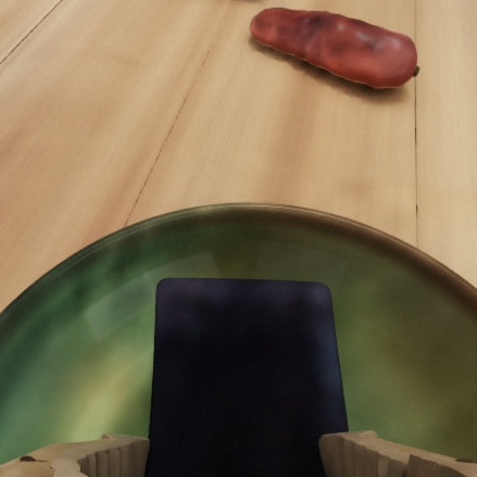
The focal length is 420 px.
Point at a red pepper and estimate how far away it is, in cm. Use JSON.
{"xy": [277, 29], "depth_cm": 31.9}
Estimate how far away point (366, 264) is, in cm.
17.2
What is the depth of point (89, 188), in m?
0.25
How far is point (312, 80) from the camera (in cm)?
31.4
